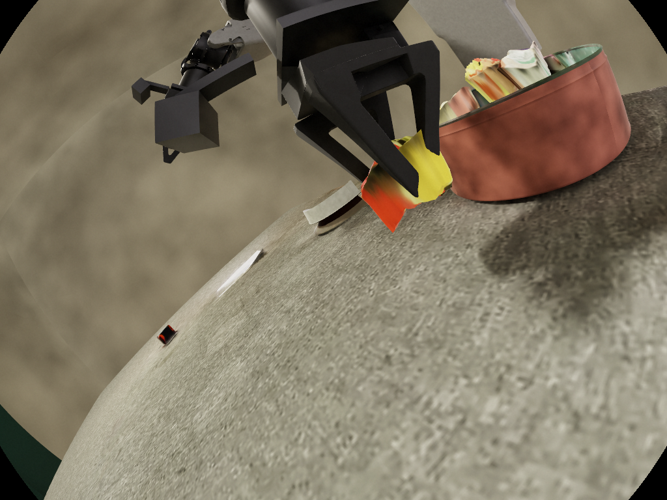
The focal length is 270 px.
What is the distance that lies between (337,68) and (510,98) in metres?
0.123

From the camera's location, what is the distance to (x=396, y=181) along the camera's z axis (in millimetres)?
126

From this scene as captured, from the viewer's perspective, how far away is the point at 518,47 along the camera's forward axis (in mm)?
303

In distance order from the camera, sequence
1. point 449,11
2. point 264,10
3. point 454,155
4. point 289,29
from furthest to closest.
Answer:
point 449,11, point 454,155, point 264,10, point 289,29

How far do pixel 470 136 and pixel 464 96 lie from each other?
0.092m

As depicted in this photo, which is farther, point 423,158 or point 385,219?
point 385,219

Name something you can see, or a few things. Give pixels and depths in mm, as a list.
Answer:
- pale grey semicircular block [345, 203]: 433 mm
- round reddish tin [539, 159]: 140 mm

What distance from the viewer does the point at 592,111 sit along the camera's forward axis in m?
0.101

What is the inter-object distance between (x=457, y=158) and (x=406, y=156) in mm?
109

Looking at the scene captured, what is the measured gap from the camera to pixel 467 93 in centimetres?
21.8

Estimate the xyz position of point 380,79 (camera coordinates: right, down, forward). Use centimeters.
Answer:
(2.1, -7.7, 10.2)

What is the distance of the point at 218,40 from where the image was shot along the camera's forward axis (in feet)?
1.071

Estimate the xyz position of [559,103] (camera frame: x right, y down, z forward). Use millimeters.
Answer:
(146, -95, 109)

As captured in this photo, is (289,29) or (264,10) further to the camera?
(264,10)

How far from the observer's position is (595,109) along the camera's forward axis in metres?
0.099

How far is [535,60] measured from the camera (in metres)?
0.169

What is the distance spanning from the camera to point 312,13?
7.5 cm

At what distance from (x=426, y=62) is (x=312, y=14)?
0.055 meters
